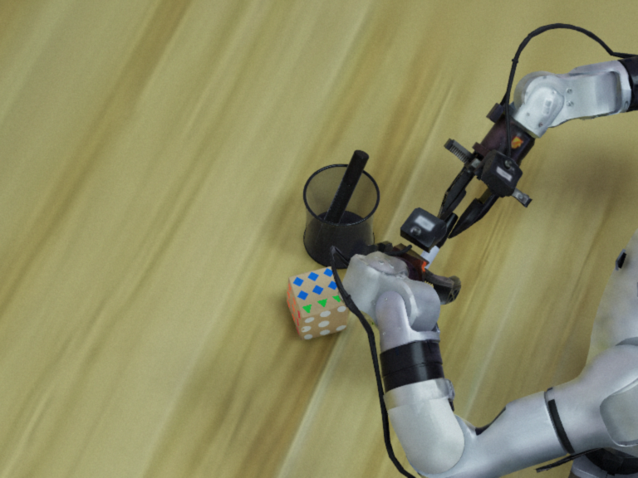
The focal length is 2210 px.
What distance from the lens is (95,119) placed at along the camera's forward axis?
8.791ft

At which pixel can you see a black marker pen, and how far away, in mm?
(345, 191), 2527 mm

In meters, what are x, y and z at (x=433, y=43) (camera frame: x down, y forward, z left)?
(-0.244, 2.761, -0.143)

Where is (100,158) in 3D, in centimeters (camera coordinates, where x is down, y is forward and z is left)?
(-9.7, 264.7, 26.2)

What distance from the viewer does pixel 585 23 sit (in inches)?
109.69

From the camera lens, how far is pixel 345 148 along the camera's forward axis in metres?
2.664

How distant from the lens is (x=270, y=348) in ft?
8.204

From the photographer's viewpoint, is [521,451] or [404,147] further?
[404,147]

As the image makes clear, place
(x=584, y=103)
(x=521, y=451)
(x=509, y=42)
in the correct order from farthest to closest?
(x=509, y=42)
(x=584, y=103)
(x=521, y=451)

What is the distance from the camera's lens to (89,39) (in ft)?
9.025

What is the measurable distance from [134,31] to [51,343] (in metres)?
0.466

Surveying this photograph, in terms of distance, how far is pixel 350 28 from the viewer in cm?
277.2

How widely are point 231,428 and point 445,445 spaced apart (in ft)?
1.280

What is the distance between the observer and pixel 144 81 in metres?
2.715

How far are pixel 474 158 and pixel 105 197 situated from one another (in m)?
0.479

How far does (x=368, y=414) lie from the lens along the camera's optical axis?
245.5cm

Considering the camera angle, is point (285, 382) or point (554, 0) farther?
point (554, 0)

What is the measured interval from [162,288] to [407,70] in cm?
43.8
